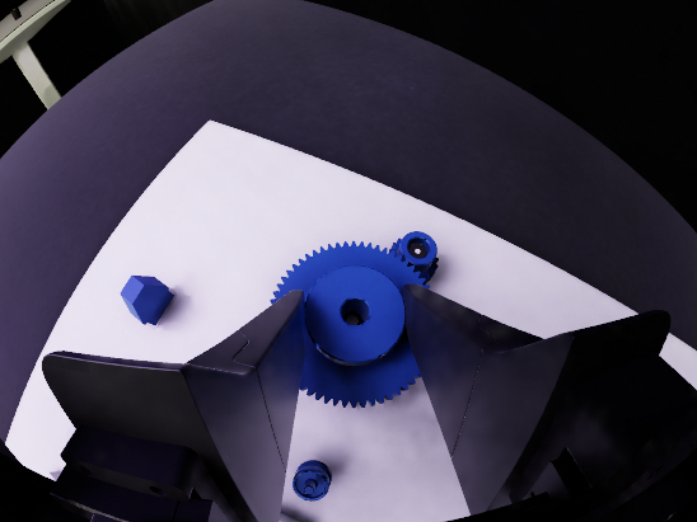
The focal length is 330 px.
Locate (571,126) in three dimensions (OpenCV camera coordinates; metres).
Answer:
(0.184, -0.109, 0.209)

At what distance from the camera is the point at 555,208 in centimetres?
17.3

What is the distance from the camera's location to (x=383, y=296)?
106mm

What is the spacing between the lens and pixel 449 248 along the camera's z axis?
153 mm

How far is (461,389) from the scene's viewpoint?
0.067m

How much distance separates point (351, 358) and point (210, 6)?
42.5 centimetres

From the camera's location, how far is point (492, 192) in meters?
0.176

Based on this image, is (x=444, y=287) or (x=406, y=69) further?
(x=406, y=69)

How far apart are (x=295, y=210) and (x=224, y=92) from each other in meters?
0.131

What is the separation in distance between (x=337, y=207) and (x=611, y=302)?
0.536 ft

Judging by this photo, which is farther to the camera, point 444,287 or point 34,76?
point 34,76

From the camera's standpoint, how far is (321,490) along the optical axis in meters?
0.098

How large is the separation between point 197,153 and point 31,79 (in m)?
1.267

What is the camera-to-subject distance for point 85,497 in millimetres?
28

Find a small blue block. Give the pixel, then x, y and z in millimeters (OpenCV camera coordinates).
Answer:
(145,299), at (-85, 17, 118)

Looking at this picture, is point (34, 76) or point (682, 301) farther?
point (34, 76)

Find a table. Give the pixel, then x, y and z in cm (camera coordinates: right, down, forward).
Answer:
[29, 71], at (-112.3, -65.1, 60.3)

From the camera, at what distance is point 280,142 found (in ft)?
0.612

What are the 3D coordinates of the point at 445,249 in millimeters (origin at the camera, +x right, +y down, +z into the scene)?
(47, -5, 153)
